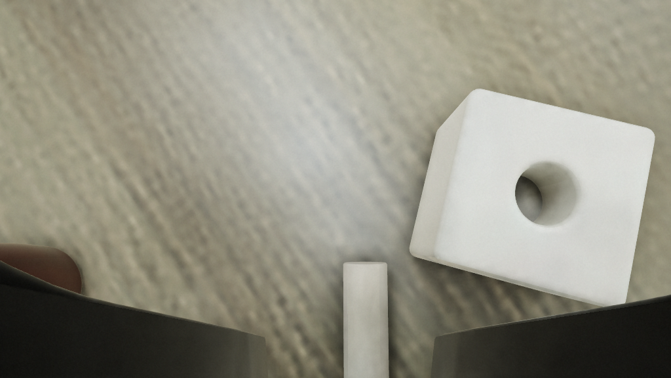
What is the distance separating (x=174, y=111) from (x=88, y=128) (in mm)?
19

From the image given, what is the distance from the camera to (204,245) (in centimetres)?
10.3

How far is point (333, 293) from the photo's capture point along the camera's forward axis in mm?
102

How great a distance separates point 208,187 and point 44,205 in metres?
0.04

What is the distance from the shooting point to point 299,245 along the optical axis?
0.10 meters

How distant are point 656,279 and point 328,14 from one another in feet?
0.30

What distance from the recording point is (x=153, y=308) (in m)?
0.10

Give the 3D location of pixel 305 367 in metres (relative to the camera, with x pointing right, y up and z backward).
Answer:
(-0.006, -0.037, -0.100)

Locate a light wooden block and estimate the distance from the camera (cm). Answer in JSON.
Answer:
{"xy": [555, 229], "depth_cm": 7.4}

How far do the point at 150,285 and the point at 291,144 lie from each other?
43mm

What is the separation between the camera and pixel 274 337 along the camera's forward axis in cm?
10.1

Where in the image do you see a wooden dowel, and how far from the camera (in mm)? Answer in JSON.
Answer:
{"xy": [372, 283], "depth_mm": 93}

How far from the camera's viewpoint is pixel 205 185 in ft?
0.34

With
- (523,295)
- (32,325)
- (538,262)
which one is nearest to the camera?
(32,325)

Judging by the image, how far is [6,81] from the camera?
10.7cm

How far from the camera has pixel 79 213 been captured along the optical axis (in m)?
0.10

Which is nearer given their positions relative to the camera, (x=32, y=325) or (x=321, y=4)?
(x=32, y=325)

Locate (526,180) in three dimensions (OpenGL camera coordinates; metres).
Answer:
(0.035, 0.002, -0.089)

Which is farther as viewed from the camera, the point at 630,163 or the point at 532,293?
the point at 532,293
